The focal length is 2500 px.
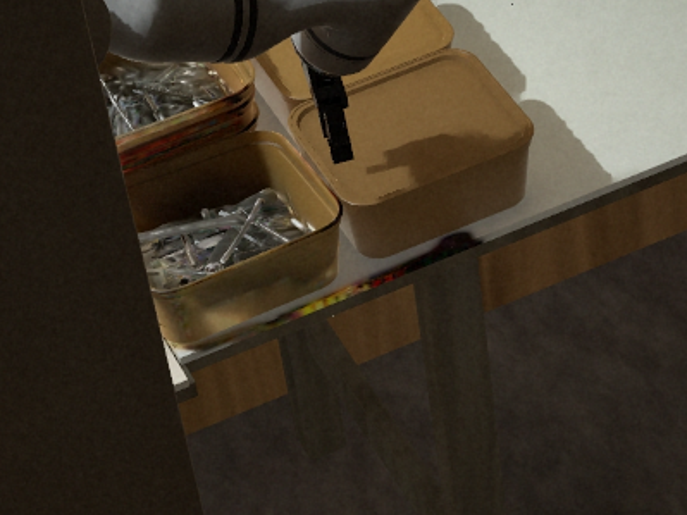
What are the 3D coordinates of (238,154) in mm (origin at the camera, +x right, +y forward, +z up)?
(-91, 2167, 89)

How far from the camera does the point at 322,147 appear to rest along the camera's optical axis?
214.4 centimetres

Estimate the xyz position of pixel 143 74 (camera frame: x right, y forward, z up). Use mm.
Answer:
(-180, 2258, 165)

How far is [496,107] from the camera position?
215.5 centimetres

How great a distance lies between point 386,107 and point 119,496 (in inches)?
28.41

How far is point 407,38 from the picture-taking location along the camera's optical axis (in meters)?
2.240

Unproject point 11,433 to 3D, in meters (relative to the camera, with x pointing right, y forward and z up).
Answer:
(-0.190, 1.431, -0.101)

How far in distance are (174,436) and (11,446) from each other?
13.9 centimetres

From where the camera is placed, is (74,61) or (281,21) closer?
(74,61)

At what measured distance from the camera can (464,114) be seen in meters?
2.154

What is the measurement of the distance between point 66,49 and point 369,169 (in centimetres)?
80.4

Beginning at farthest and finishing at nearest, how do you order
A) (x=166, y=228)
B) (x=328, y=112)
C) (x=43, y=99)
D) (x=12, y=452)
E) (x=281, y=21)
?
(x=166, y=228) > (x=328, y=112) > (x=281, y=21) > (x=12, y=452) > (x=43, y=99)

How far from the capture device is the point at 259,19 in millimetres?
1717

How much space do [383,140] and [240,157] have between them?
0.418 ft

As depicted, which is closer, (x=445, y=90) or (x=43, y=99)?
(x=43, y=99)

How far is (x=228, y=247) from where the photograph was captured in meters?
2.128

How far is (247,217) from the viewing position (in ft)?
7.055

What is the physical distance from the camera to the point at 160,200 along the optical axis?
2.163 m

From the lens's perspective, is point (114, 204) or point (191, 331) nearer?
point (114, 204)

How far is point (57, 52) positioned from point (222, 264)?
80.7 cm

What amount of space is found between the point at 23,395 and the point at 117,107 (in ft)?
2.558

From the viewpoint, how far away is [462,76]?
219.2 cm

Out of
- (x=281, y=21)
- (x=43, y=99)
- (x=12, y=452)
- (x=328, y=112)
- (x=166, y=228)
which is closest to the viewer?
(x=43, y=99)
